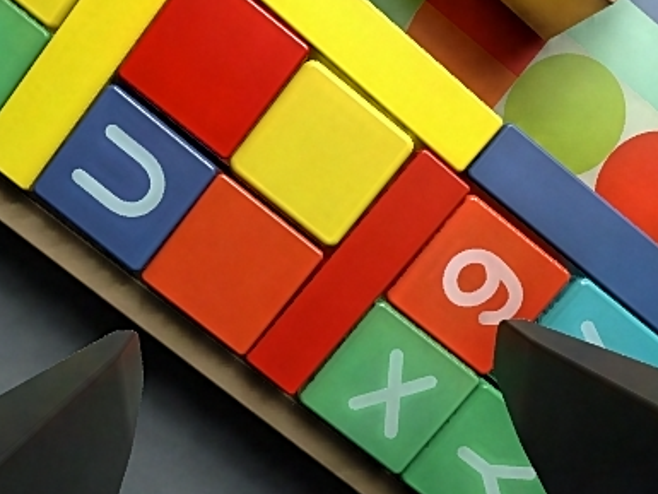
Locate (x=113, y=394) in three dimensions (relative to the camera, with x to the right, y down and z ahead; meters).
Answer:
(-0.033, 0.022, 0.087)

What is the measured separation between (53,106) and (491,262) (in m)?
0.098

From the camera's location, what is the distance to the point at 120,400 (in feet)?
0.295

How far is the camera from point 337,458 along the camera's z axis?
14.2 cm

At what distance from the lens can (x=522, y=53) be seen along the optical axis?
0.535 feet

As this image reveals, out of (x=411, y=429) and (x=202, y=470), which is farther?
(x=202, y=470)

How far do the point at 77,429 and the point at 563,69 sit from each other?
0.144 m

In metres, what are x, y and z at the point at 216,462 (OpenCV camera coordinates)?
(-0.033, 0.062, 0.169)

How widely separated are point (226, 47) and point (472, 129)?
0.054m

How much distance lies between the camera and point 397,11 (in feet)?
0.521

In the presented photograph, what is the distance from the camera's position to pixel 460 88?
132 mm

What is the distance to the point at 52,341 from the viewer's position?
0.528ft

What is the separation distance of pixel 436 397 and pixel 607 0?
88mm

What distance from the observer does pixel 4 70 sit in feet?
0.398

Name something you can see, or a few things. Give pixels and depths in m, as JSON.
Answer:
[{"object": "blue cube", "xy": [132, 163], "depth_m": 0.126}, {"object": "long yellow block", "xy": [55, 82], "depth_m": 0.123}, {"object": "yellow cube", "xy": [287, 152], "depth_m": 0.129}]

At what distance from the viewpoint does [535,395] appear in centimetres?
9.6

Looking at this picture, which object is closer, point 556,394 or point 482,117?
point 556,394

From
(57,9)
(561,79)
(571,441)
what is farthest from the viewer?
(561,79)
